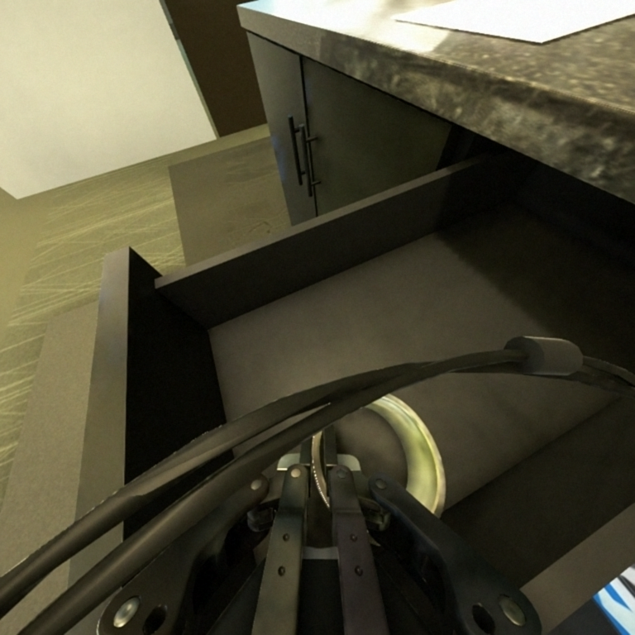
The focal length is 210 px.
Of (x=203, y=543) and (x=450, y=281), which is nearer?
(x=203, y=543)

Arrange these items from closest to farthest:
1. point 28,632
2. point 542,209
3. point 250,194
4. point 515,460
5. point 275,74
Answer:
point 28,632
point 515,460
point 542,209
point 275,74
point 250,194

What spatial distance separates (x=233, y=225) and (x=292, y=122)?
1150 millimetres

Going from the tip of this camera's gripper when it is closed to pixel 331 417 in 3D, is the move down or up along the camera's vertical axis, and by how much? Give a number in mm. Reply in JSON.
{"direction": "up", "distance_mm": 63}

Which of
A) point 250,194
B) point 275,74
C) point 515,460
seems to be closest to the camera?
point 515,460

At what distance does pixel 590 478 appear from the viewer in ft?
0.39

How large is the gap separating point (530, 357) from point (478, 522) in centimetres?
12.9

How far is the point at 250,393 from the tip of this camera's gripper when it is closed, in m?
0.09

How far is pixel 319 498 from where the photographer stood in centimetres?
16.8

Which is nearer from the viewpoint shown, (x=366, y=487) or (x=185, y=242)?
(x=366, y=487)

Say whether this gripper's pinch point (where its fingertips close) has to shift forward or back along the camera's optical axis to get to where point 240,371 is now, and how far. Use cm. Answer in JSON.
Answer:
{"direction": "forward", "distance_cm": 7.5}

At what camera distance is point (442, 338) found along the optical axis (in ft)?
0.73

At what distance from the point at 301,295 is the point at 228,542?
0.716ft

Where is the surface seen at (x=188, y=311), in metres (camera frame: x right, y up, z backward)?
(-0.137, 0.007, -0.219)

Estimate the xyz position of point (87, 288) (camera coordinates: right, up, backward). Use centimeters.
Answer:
(-145.3, 18.0, -130.9)

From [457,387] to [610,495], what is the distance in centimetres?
10.0

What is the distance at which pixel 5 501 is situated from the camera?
0.78 meters

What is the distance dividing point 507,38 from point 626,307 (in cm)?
29.6

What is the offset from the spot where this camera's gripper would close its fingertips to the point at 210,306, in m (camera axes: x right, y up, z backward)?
(-0.118, 0.098, -0.076)

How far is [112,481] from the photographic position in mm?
93

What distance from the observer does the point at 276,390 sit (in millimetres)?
213

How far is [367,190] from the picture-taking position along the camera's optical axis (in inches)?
15.35

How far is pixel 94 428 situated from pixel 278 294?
0.19 metres

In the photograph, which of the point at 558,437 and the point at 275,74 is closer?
the point at 558,437

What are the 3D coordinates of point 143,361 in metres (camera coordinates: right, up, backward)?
(-0.112, -0.028, -0.133)

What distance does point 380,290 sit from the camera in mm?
260

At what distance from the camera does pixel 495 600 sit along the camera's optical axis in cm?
6.3
